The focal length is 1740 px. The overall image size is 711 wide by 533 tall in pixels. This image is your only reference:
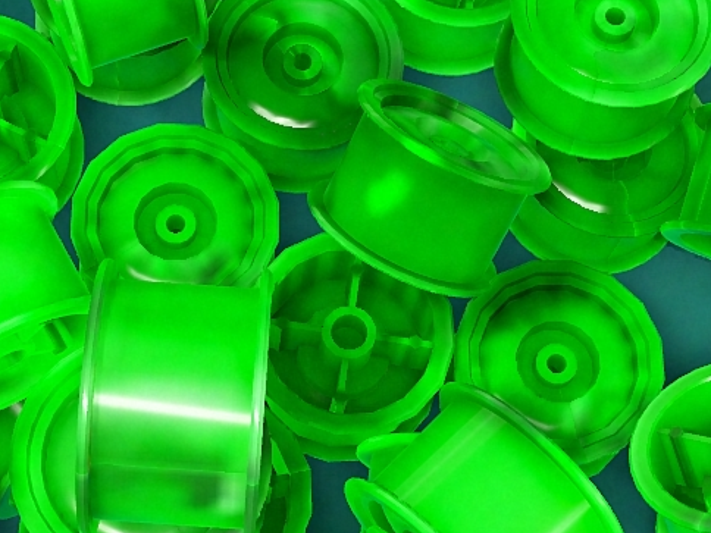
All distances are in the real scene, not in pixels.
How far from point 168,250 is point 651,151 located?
0.269 feet

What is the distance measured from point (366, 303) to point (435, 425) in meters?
0.06

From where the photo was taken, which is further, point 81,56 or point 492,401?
point 81,56

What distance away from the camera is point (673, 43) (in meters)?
0.27

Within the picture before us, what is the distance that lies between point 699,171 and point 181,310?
105 mm

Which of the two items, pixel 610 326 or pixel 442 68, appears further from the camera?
pixel 442 68

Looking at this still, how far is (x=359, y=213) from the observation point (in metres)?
0.27

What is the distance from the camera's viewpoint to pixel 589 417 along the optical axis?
275 millimetres

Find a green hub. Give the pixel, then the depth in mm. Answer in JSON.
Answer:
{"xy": [154, 435], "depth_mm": 195}

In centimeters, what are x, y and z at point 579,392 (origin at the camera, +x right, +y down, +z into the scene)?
(3.6, 2.0, 27.9)

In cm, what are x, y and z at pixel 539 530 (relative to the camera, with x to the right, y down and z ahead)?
(2.4, 3.4, 22.6)

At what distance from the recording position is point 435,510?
225mm

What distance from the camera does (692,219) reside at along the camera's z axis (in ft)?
0.88

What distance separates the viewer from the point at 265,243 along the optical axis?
0.912ft

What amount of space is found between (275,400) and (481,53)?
0.08 m

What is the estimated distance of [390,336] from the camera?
0.906 feet

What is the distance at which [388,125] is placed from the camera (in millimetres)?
262
